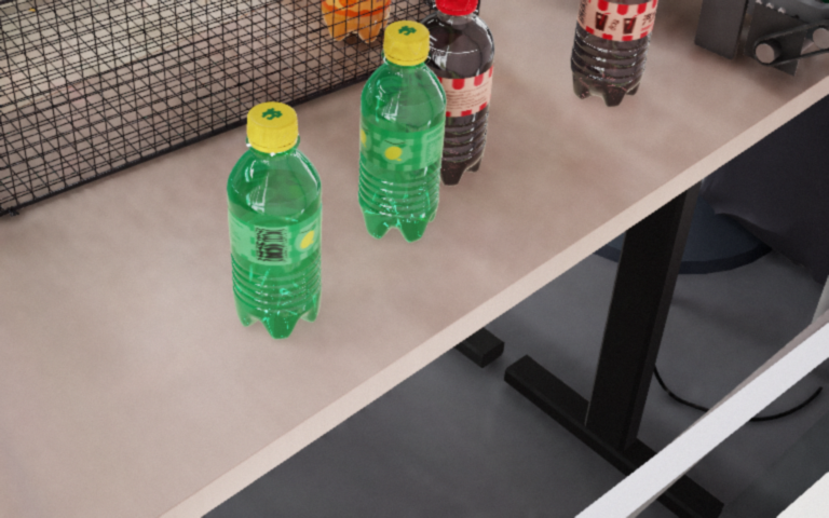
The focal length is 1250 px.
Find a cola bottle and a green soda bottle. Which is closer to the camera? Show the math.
Cola bottle: pixel (623, 24), depth ≈ 98.4 cm
Green soda bottle: pixel (257, 209), depth ≈ 74.3 cm
Depths: 74.3 < 98.4
Answer: green soda bottle
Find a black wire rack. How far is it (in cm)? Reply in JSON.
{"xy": [331, 89], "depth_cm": 103.5}
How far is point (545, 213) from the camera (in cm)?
93.2
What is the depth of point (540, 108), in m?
1.04
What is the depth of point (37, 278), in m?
0.85
